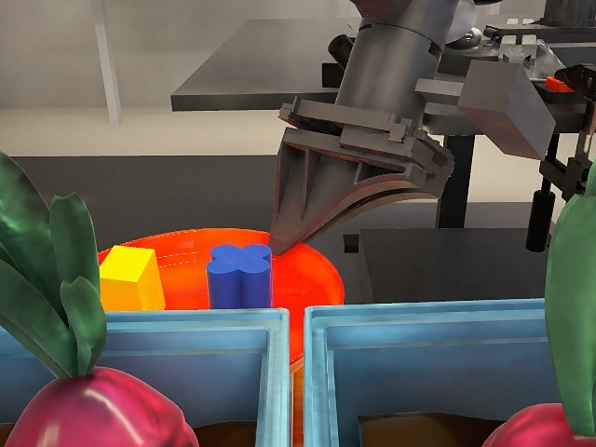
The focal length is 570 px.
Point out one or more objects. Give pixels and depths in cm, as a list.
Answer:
- toy radish (11, 279): 13.1 cm

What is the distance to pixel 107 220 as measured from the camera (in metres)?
2.051

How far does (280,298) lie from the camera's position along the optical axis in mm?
359

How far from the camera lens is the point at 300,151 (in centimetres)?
38.9

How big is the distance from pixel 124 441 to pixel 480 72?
0.239 meters

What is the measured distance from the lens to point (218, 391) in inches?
7.57

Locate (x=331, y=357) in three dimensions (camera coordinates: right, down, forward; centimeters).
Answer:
(1.1, 4.3, 18.3)

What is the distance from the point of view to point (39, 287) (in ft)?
0.476

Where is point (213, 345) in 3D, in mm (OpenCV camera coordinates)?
(-28, 40, 188)

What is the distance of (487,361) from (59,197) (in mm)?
142

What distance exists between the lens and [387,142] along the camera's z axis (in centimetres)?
32.4

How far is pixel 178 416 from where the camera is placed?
0.160 m

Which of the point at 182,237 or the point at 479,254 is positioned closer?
the point at 182,237

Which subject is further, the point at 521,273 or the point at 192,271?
the point at 521,273

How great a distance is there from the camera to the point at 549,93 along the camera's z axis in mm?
599

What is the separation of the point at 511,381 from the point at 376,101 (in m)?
0.199

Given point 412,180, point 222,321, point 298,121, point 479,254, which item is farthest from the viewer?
point 479,254

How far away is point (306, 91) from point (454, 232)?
100.4 cm
